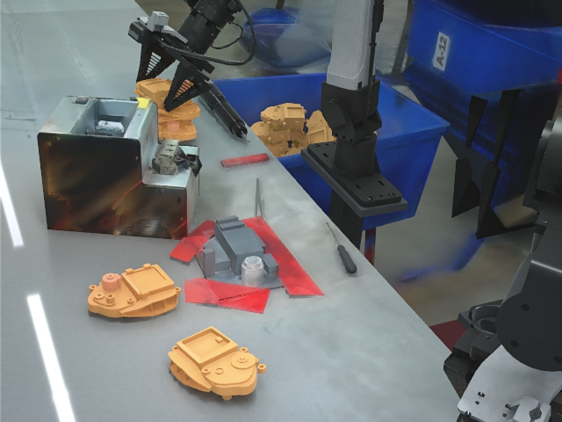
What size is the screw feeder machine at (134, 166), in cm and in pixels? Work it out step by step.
True size ≈ 20.3 cm
Opposite edges: (39, 159), (199, 171)
Apparent size = √((199 − 39)² + (171 − 159)²) = 160 px
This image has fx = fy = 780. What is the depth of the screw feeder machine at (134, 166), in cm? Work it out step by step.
Depth = focal length × true size / apparent size = 780 × 20.3 / 160 = 99.0 cm
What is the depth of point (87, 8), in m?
1.90
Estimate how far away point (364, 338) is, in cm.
89.0
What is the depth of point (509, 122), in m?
2.31
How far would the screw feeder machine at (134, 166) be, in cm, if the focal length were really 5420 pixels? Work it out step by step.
Depth = focal length × true size / apparent size = 5420 × 20.3 / 160 = 687.7 cm
